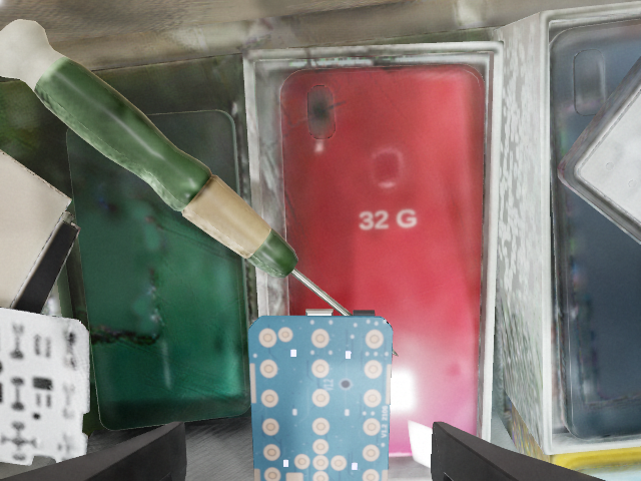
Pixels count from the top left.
Question: Looking at this photo, is the blue circuit board at x=304, y=415 or the green screwdriver at x=169, y=163 farther from where the picture was taken? Return JSON.
Answer: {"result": "blue circuit board"}

Question: Looking at this photo, is the point at x=193, y=198 or the point at x=262, y=432 farther from where the picture was taken? Return JSON.
Answer: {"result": "point at x=262, y=432"}

Question: Looking at this photo, is the point at x=388, y=448 or the point at x=208, y=216 farther from where the picture was taken? Return JSON.
Answer: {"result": "point at x=388, y=448"}

Question: I'd like the distance from the camera to the point at x=352, y=403. (Unit: centimetres) Return JSON.
Answer: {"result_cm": 17.0}

Question: Find out if the point at x=354, y=328 is farther than 40 cm from the camera
Return JSON.
Answer: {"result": false}

Question: What's the camera depth reading for the point at x=390, y=403, in centimetres? Return JSON.
Answer: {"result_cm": 17.0}

Question: Give an estimate of the distance between the point at x=390, y=403 and the green screwdriver at x=169, y=163. (Unit: centimetres) Return JSON.
Answer: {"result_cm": 9.0}

